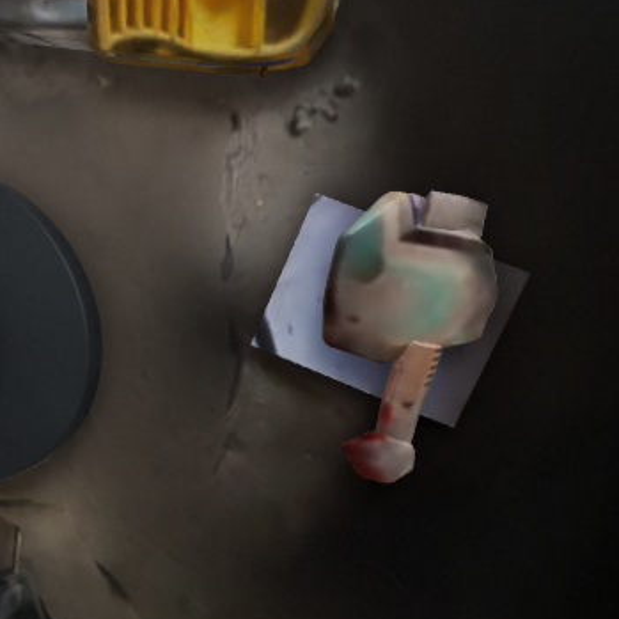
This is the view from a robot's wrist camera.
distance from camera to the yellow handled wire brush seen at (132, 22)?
0.205 m
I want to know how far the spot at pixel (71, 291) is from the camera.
0.214 m
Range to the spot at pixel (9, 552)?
0.235 m
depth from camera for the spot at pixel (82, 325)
0.214 m
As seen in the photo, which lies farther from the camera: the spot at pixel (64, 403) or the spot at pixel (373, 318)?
the spot at pixel (64, 403)
